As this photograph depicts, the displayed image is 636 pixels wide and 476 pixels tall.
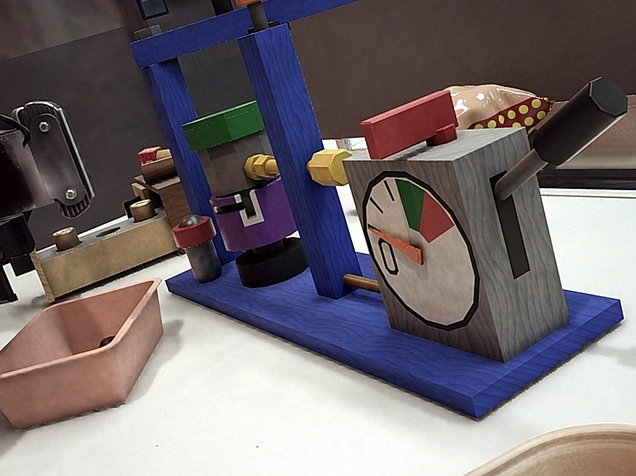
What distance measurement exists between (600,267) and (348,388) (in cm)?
18.6

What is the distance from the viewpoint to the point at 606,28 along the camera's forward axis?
2.417ft

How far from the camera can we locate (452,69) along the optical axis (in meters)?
0.918

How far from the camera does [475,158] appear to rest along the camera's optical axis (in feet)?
1.223

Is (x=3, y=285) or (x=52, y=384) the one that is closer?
(x=52, y=384)

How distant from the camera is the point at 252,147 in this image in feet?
1.979

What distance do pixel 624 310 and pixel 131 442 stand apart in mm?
295

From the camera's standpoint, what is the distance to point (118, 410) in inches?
20.30

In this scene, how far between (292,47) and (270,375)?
21.4cm

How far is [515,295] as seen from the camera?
39.4cm

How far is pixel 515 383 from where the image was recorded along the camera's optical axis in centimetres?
38.8

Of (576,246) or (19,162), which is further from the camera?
(576,246)

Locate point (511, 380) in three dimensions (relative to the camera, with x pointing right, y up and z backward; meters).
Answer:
(0.095, -0.070, -0.386)

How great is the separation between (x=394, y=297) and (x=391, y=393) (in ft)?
0.190

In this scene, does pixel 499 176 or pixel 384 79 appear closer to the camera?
pixel 499 176

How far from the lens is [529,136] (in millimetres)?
812

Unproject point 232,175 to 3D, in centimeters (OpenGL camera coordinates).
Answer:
(-6.6, 4.8, -60.3)
